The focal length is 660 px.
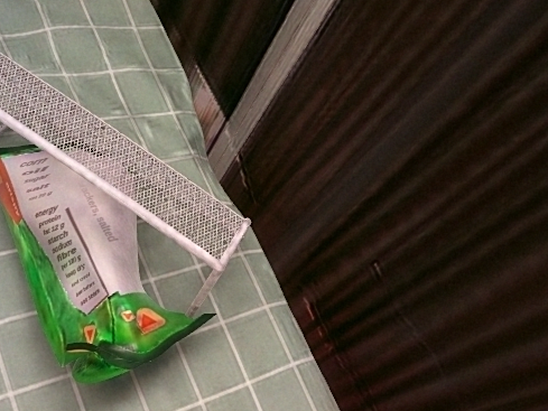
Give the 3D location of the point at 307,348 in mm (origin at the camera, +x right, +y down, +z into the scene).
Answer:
(26, 110, 504)

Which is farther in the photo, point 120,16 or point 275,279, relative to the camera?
point 120,16

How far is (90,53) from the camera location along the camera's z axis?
54.9 cm

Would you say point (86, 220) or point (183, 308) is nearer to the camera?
point (86, 220)

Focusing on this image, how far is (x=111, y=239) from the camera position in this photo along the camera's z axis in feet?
1.364

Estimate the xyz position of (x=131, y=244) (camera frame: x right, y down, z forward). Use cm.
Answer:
(-9.6, 2.7, 44.2)

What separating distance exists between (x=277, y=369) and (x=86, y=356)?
6.01 inches

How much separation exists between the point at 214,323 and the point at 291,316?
0.216ft

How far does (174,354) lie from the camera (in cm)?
45.9

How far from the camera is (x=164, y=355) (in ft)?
1.494

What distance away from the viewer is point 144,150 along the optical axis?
1.252 feet

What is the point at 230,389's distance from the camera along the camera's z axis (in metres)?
0.462

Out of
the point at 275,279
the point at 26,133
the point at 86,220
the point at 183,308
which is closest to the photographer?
the point at 26,133

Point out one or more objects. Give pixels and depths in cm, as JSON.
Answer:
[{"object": "green snack bag", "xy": [100, 240], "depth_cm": 40.8}]

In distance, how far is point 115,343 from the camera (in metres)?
0.375

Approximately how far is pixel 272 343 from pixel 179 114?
210mm

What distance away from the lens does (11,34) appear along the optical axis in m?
0.533
